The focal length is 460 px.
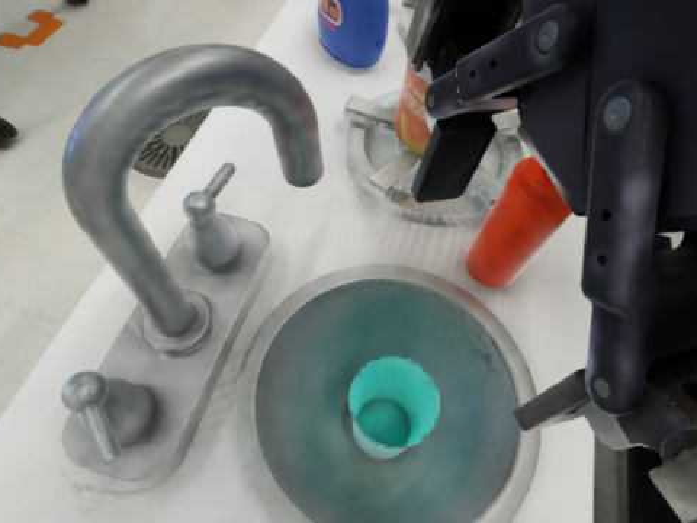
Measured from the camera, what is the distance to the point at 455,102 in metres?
0.139

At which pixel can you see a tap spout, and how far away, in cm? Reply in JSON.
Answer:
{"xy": [115, 146], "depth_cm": 14.2}

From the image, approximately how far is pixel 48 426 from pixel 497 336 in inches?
9.75

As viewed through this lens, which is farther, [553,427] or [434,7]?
[553,427]

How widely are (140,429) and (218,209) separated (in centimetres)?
15.0

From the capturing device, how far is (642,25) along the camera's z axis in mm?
82

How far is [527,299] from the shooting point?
0.288 m

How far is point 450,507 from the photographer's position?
0.250 m

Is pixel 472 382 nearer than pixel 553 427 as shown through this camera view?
No

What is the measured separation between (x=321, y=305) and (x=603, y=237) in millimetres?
214

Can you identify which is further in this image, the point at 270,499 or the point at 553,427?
the point at 553,427

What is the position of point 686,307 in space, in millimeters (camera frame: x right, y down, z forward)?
(69, 9, 93)

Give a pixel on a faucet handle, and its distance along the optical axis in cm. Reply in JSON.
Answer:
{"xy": [113, 410], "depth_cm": 20.1}

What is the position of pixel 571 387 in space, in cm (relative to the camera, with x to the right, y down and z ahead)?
(5.5, 3.1, 11.3)

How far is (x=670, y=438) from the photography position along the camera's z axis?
0.088 m

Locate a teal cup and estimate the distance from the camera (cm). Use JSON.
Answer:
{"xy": [400, 392], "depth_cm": 29.5}

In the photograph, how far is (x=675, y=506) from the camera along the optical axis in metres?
0.085

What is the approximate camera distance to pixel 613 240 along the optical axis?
0.288 feet

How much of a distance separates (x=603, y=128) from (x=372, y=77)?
337 mm

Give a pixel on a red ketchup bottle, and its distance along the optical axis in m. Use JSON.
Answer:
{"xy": [492, 265], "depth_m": 0.269}

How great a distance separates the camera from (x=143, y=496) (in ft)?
0.738
